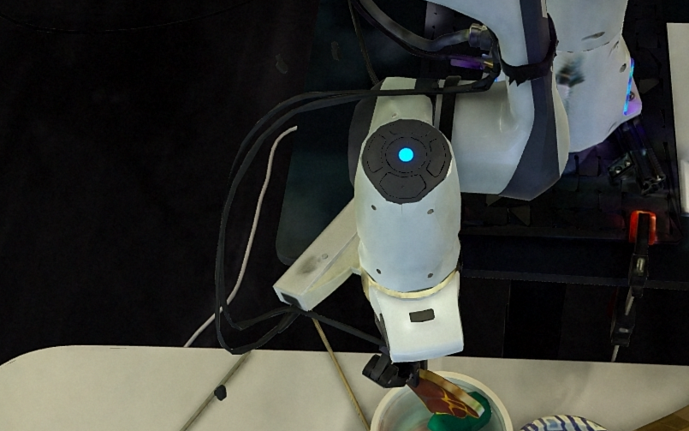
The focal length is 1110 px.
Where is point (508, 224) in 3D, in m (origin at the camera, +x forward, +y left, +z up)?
(1.234, -0.183, -0.011)

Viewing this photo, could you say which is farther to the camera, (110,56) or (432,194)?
(110,56)

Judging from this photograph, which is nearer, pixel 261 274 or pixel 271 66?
pixel 261 274

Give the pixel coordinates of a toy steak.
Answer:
(449, 401)

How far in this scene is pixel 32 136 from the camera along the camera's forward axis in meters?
2.57

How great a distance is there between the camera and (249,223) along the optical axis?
238.6 cm

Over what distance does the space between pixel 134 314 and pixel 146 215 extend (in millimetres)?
252

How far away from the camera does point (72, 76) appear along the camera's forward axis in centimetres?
267.4

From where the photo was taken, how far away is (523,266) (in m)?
1.22

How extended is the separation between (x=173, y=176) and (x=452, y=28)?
1183 millimetres

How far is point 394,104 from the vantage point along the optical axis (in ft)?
3.01

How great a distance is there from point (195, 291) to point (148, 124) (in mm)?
484

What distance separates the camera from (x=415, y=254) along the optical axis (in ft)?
2.92

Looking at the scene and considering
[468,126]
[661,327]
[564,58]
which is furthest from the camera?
[661,327]

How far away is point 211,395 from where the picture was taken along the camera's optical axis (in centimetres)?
129.9

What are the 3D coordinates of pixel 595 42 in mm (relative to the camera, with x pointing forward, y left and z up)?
(1125, -252, 174)

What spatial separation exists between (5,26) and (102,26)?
0.25 meters

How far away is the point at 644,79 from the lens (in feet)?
4.43
